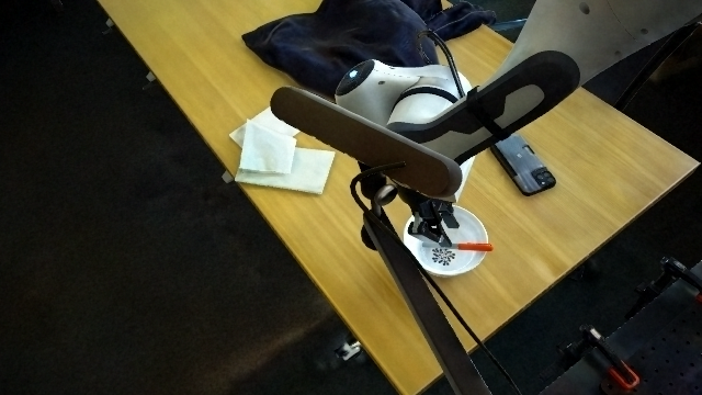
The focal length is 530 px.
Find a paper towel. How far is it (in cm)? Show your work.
Position in the image: (260, 140)
Edges: (243, 145), (293, 153)
Size in pixels = √((293 − 243)² + (153 − 145)²) = 51 px
True size ≈ 10.9 cm
Depth = focal length × true size ÷ size in pixels = 530 × 10.9 ÷ 51 = 113.3 cm
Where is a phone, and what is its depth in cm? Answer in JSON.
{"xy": [528, 180], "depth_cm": 104.9}
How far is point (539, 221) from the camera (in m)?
1.007
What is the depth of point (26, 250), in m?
1.975
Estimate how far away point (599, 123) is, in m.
1.137
